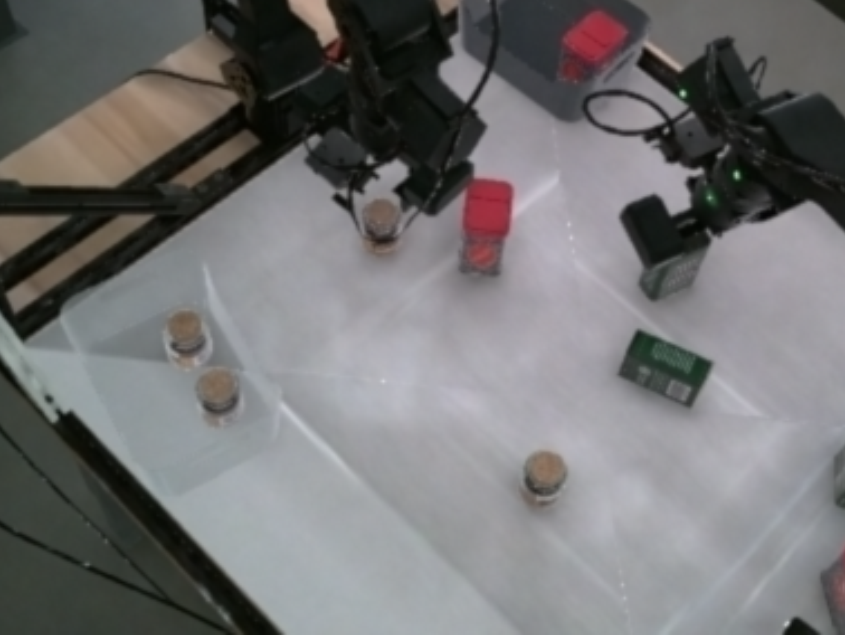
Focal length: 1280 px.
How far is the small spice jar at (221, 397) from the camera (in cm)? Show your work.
Physical size ≈ 4.1 cm
Opposite edges: (197, 397), (243, 397)
Size in pixels = 243 - 197 = 46 px
Depth = focal length * physical size / size in pixels = 1280 * 4.1 / 46 = 114.1 cm
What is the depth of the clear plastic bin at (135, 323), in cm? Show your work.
Physical size ≈ 20.5 cm
Opposite edges: (126, 272), (230, 469)
Size in pixels = sqrt((230 - 126)^2 + (469 - 272)^2) = 223 px
Depth = focal length * physical size / size in pixels = 1280 * 20.5 / 223 = 117.7 cm
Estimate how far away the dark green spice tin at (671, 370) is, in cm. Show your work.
Physical size ≈ 8.1 cm
Opposite edges: (626, 350), (704, 386)
Size in pixels = sqrt((704 - 626)^2 + (386 - 350)^2) = 86 px
Depth = focal length * physical size / size in pixels = 1280 * 8.1 / 86 = 120.6 cm
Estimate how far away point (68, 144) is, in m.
1.347
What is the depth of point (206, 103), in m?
1.398
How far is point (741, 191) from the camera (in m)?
1.090
